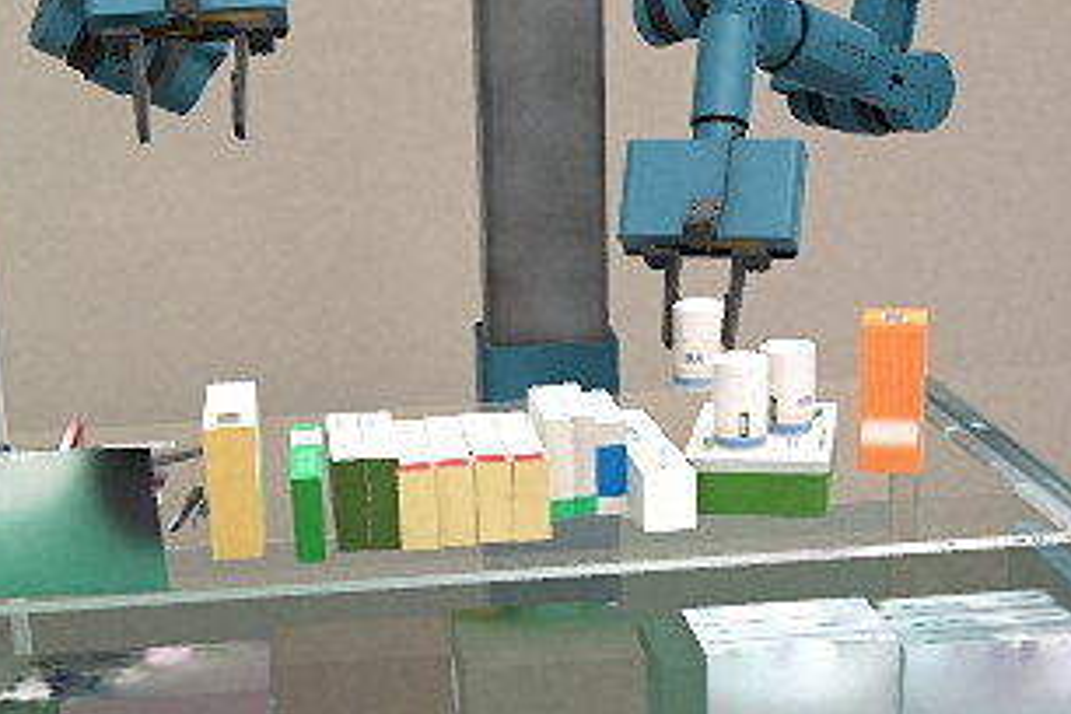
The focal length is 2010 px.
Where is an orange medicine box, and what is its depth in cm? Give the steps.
Location: (904, 330)
Edges: (889, 471), (895, 308)
Apparent span = √((895 - 889)² + (471 - 308)²) = 163 px
Real span ≈ 12.7 cm
Depth = focal length × real span / apparent span = 2010 × 12.7 / 163 = 156.6 cm
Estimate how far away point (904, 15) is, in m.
1.91
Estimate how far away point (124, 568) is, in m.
1.40
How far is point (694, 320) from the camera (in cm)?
159.1
